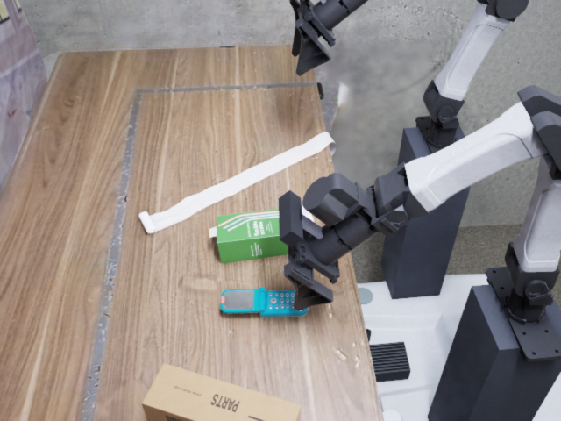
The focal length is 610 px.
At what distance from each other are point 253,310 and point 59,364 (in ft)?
1.099

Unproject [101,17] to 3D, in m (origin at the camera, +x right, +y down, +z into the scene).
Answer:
(-0.508, -0.547, 1.713)

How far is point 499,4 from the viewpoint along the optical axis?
1.160 m

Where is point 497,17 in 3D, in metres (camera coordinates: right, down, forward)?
(0.427, -0.380, 1.191)

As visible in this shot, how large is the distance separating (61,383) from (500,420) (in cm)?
84.0

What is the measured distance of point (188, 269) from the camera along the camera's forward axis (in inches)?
45.51

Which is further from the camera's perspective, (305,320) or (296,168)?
(296,168)

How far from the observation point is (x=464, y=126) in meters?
2.078

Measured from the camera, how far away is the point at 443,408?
1342 mm

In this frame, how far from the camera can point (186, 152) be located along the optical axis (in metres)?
1.418

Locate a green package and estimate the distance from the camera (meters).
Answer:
(241, 243), 1.140 meters

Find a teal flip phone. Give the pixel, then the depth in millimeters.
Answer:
(230,302), 1071 millimeters

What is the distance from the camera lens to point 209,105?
155.7 cm

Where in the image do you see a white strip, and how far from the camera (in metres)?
(190, 203), 1.287 metres

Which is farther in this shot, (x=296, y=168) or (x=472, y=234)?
(x=472, y=234)

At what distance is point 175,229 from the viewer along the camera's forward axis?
1.234 meters

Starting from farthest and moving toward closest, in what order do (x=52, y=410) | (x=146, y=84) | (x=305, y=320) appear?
(x=146, y=84), (x=305, y=320), (x=52, y=410)

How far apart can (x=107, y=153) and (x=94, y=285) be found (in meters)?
0.401

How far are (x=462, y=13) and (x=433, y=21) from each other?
8.5cm

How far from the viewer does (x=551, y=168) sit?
2.710 ft
